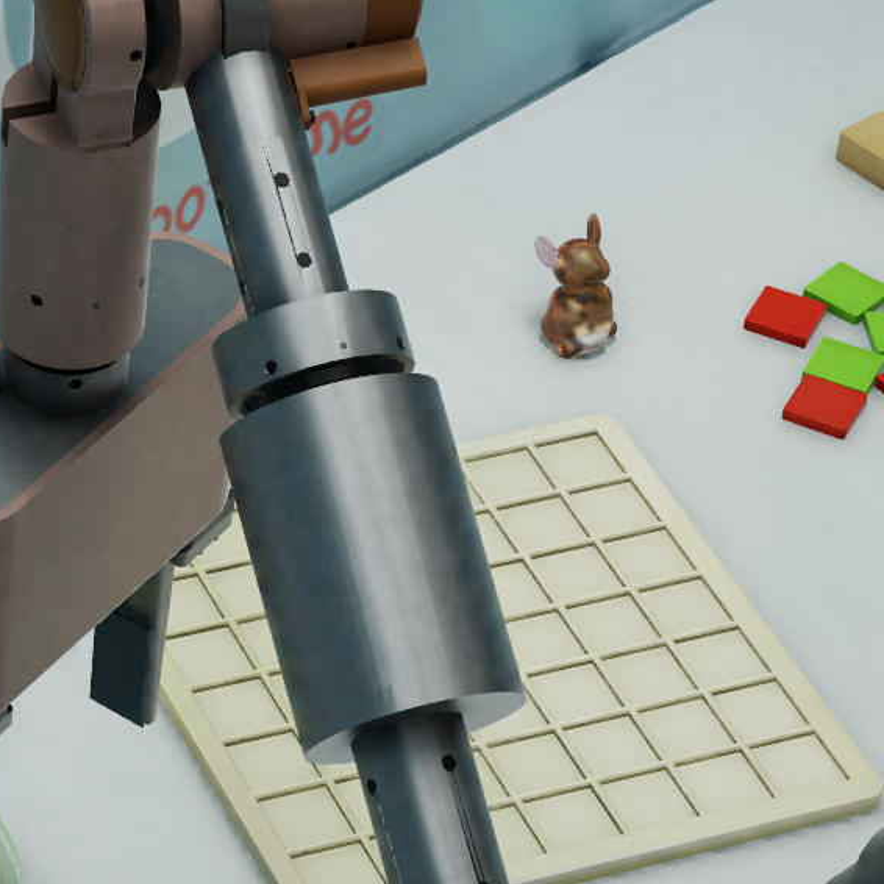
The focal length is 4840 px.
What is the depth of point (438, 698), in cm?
122.5
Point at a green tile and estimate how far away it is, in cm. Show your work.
Position in the image: (851, 299)
Endpoints: (818, 278), (877, 309)
Apparent size = sqrt((877 - 818)^2 + (309 - 278)^2) = 67 px
True size: about 2.6 cm
Distance from the camera = focal length * true size / apparent size = 4840 * 2.6 / 67 = 187.8 cm
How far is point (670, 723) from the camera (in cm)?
169.1
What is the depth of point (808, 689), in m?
1.705
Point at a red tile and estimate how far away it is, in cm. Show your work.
Position in the image: (806, 406)
Endpoints: (792, 395), (858, 418)
Apparent size = sqrt((858 - 792)^2 + (418 - 395)^2) = 70 px
True size: about 2.6 cm
Distance from the camera = focal length * true size / apparent size = 4840 * 2.6 / 70 = 179.8 cm
